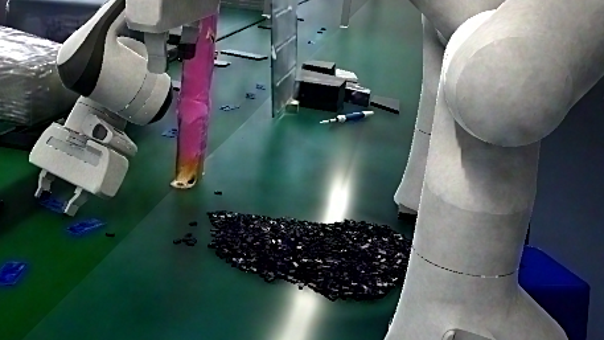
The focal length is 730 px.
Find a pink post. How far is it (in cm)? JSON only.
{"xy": [196, 143], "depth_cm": 131.2}
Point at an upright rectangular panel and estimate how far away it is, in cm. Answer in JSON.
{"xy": [287, 74], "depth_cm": 207.2}
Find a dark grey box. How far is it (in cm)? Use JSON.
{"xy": [324, 98], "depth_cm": 202.3}
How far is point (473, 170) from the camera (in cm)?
71.7
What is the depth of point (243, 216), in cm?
117.7
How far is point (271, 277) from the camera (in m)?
0.998
